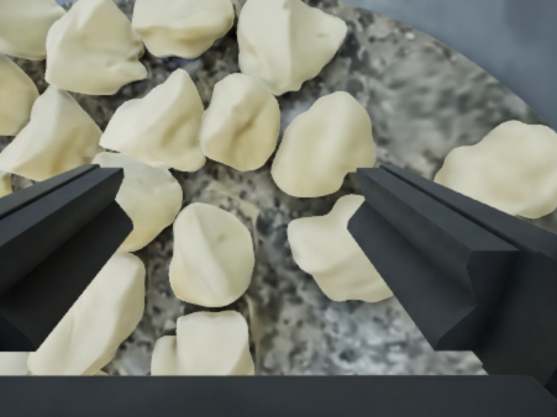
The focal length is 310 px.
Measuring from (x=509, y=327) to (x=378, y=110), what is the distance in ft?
0.536

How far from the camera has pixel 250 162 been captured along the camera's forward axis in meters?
0.161

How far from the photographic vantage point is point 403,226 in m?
0.076

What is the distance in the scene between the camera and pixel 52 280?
5.9cm

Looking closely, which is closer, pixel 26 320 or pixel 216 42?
pixel 26 320

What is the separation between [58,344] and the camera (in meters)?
0.129

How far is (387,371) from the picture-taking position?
0.161m

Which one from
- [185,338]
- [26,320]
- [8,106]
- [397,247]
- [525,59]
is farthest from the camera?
[525,59]

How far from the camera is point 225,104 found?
0.160 meters

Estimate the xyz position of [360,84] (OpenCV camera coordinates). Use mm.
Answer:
(46, -72, 199)

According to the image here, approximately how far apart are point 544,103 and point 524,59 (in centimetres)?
3.1

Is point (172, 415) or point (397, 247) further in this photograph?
point (397, 247)

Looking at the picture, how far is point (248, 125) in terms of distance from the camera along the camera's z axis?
0.157m

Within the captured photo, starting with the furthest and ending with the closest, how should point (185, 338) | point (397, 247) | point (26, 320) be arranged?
point (185, 338) > point (397, 247) > point (26, 320)

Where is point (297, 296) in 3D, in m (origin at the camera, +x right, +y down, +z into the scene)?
(0.009, 0.050, 0.168)

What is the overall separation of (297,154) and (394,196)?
0.089 meters

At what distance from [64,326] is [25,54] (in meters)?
0.162

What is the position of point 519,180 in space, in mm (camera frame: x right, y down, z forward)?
(109, -11, 157)

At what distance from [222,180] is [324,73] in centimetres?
8.9

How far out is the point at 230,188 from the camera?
0.181 metres

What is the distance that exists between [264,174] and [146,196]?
68 mm

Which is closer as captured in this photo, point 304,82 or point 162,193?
point 162,193

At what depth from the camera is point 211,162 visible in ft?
0.606
